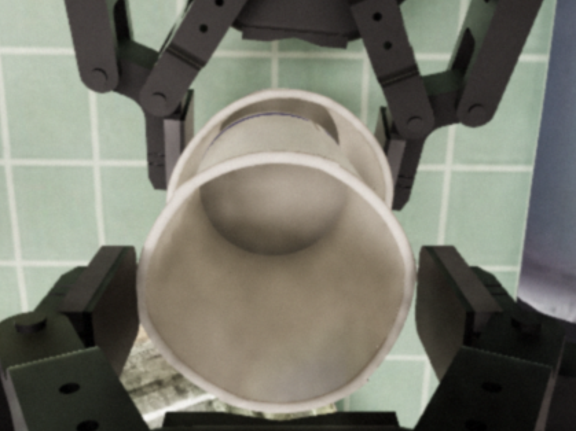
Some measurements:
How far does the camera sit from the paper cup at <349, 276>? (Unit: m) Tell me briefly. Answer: Relative to the camera, the paper cup at <349, 276> sits at a depth of 0.199 meters.
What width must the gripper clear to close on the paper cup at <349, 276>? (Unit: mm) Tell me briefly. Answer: Side to side, the width of the paper cup at <349, 276> is about 63 millimeters.
